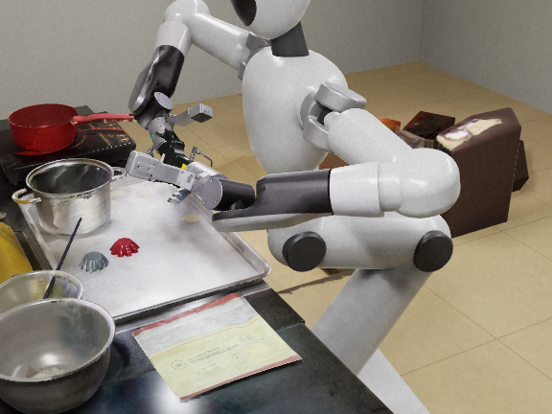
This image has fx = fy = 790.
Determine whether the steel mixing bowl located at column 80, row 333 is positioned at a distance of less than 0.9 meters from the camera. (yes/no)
no
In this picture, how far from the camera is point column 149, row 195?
2.00 meters
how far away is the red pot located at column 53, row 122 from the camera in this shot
2.24 meters
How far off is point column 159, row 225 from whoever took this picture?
1.87 meters
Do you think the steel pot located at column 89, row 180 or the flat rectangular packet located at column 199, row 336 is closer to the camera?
the flat rectangular packet
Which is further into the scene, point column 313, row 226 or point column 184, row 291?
point column 313, row 226
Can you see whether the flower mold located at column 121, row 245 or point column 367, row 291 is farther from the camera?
point column 367, row 291
